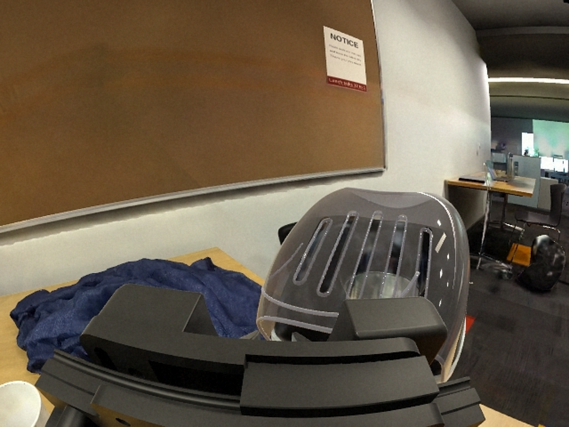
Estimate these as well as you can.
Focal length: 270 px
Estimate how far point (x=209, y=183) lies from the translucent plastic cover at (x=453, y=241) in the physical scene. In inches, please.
30.9 inches or so.
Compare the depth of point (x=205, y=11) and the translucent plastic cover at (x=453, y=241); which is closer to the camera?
The translucent plastic cover at (x=453, y=241) is nearer the lens.
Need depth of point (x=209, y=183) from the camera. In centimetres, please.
The depth is 82.1 centimetres.
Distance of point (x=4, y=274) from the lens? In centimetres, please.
46.2 centimetres or so.
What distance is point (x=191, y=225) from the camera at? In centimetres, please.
It's 82.3 centimetres away.
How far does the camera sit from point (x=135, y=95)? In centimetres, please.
Around 63.1 centimetres.
